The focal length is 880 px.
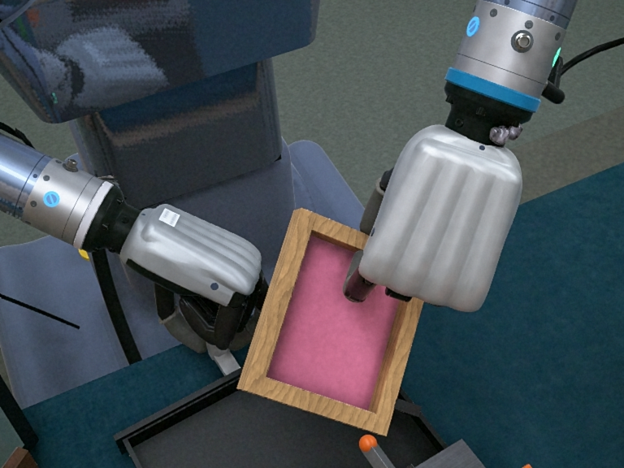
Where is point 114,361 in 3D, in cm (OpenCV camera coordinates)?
(-28.3, 18.2, 125.5)

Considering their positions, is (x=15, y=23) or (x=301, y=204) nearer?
(x=15, y=23)

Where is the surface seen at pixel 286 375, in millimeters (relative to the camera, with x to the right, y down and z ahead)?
(-18, 99, 611)

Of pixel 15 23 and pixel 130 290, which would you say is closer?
pixel 15 23

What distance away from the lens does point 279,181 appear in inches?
37.57

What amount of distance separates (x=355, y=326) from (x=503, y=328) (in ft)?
0.636

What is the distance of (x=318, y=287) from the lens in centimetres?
62.7

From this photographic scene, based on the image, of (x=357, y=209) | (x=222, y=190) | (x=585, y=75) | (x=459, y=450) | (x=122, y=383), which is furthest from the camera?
(x=585, y=75)

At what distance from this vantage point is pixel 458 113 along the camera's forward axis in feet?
1.720

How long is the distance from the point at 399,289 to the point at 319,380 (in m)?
0.115

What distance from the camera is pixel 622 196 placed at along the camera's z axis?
2.842 ft

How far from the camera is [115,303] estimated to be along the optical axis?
36.79 inches

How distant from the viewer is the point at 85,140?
2.693 ft

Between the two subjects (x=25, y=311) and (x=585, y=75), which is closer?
(x=25, y=311)

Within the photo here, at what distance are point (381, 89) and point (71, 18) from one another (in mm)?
1525

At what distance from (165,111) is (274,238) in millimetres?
252

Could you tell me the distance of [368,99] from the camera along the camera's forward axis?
2122 millimetres

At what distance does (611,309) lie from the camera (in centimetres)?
77.7

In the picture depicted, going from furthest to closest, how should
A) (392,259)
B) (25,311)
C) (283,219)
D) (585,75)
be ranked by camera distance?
(585,75) → (25,311) → (283,219) → (392,259)

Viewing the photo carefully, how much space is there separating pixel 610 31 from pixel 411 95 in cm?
56.9

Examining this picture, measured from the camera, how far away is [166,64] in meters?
0.735

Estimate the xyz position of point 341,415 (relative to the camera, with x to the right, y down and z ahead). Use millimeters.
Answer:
(21, 126, 609)

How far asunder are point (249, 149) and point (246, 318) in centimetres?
23.0
